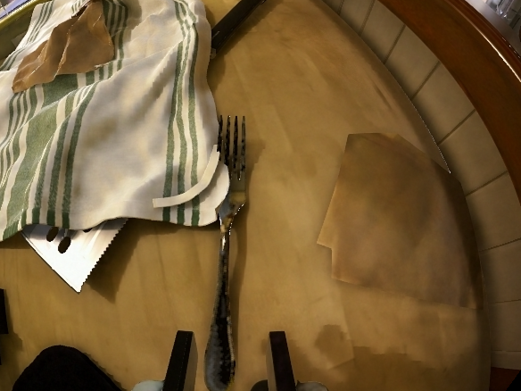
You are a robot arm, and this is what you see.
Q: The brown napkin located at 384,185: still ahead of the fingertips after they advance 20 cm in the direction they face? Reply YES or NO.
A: NO
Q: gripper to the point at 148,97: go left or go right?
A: left
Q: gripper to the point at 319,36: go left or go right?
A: right
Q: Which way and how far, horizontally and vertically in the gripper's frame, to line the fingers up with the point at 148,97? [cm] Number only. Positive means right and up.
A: [-7.6, 11.7]
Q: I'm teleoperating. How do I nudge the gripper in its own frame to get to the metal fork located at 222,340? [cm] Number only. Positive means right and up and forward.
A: [-0.7, -4.4, 3.6]
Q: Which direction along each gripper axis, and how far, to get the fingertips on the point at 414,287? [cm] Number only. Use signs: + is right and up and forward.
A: [15.3, -3.2, 5.2]
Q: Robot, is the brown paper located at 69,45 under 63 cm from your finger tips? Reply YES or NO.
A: YES
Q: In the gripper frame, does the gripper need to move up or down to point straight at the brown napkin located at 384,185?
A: up
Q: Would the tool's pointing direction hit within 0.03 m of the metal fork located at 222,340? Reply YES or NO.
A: NO
